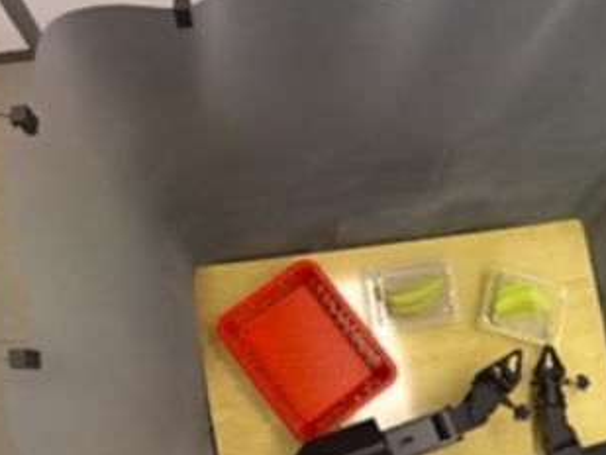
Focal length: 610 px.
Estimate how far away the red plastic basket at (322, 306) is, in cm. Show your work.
Actual size ≈ 33.9 cm
Opposite edges: (260, 288), (354, 413)
Size in pixels = √((354 − 260)² + (413 − 288)²) = 156 px
Distance from the camera = focal length × actual size ÷ size in pixels = 610 × 33.9 ÷ 156 = 132.6 cm
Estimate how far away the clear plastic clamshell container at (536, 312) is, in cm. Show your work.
Actual size ≈ 20.0 cm
Opposite edges: (484, 296), (564, 317)
Size in pixels = √((564 − 484)² + (317 − 296)²) = 83 px
Distance from the camera = focal length × actual size ÷ size in pixels = 610 × 20.0 ÷ 83 = 147.0 cm
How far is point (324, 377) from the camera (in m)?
1.365
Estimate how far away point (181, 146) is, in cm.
78.6
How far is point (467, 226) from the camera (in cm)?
153.3
